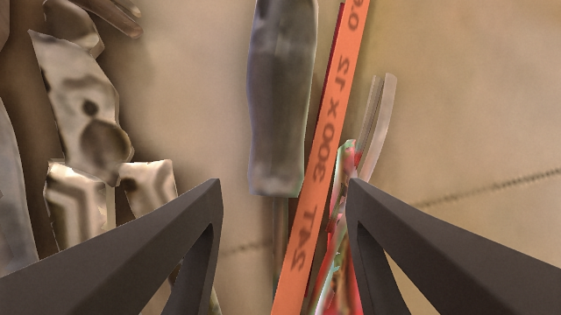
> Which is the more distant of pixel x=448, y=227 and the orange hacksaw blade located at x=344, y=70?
the orange hacksaw blade located at x=344, y=70
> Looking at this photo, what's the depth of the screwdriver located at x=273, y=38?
0.129 metres
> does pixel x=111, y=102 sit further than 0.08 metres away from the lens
yep
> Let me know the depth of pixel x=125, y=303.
0.040 metres
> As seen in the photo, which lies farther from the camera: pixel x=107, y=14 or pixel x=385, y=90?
pixel x=385, y=90
